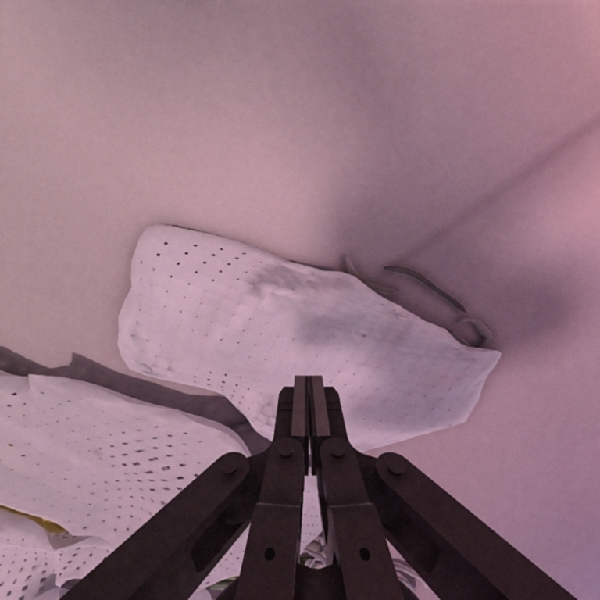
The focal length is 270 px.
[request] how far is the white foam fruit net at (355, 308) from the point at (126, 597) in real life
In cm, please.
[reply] About 16.3 centimeters.
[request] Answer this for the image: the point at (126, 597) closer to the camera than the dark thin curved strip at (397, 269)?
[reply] Yes.
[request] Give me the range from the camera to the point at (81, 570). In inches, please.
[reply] About 12.2 inches.
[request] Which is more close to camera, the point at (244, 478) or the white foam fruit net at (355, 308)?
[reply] The point at (244, 478).
